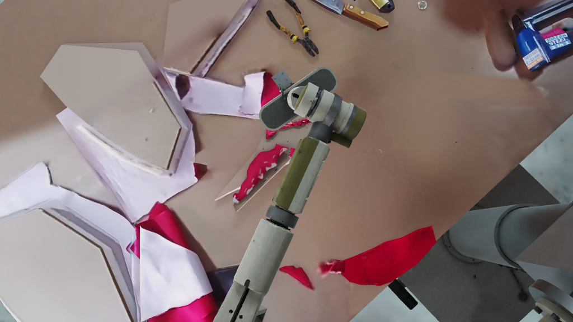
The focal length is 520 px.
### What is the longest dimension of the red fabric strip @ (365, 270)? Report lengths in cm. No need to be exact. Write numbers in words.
Twenty-two centimetres.

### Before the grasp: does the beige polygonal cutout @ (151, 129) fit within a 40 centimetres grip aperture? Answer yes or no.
Yes.

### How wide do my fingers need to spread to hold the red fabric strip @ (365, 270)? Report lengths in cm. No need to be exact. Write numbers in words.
Eight centimetres.

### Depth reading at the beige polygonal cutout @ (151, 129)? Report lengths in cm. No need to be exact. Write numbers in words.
One hundred twenty-seven centimetres.

